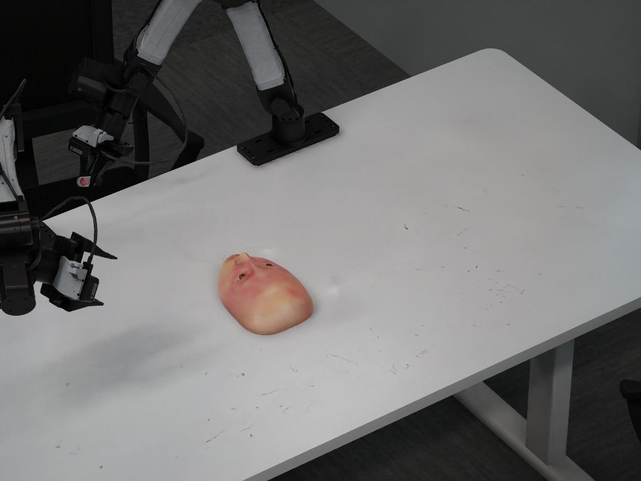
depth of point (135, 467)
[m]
4.18 metres
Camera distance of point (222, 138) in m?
6.30 metres
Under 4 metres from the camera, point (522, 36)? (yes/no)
No
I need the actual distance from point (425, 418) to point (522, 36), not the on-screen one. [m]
1.06 metres
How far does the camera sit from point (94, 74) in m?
4.76 metres
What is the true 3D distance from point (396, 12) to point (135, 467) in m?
2.53 metres
